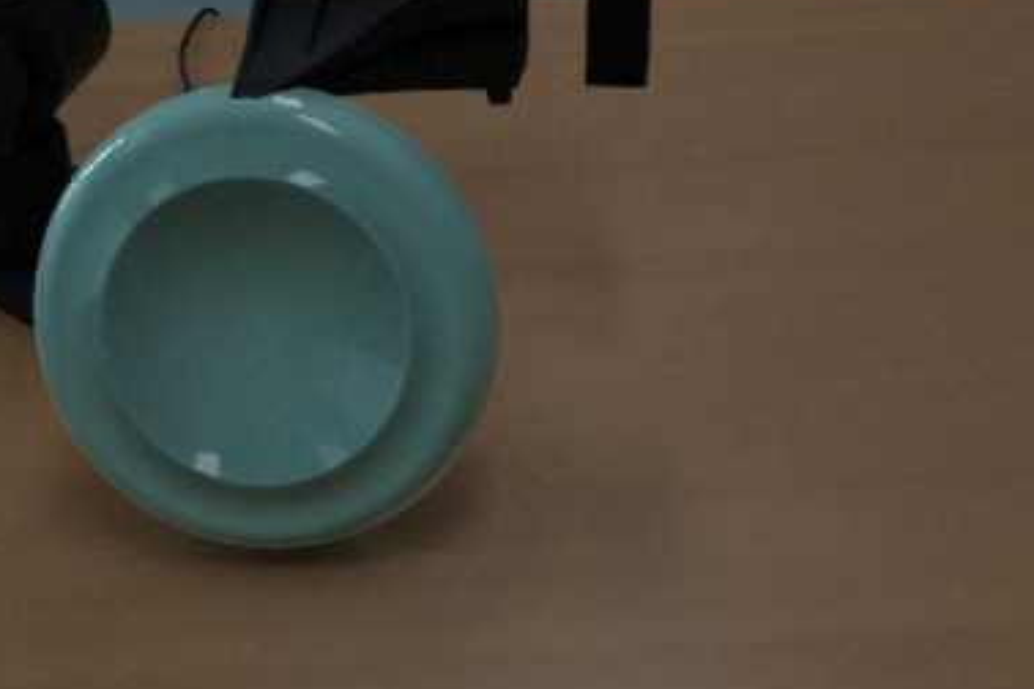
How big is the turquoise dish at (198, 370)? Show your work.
True size ≈ 17.8 cm
Edges: (32, 315), (500, 315)
Size in pixels = 500 - 32 = 468 px
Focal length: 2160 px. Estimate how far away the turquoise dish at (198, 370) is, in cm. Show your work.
Distance from the camera = focal length × true size / size in pixels = 2160 × 17.8 / 468 = 82.2 cm
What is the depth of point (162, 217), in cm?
80.5
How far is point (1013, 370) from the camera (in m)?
0.94
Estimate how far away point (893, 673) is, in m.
0.77
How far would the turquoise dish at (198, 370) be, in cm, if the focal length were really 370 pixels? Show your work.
Distance from the camera = focal length × true size / size in pixels = 370 × 17.8 / 468 = 14.1 cm
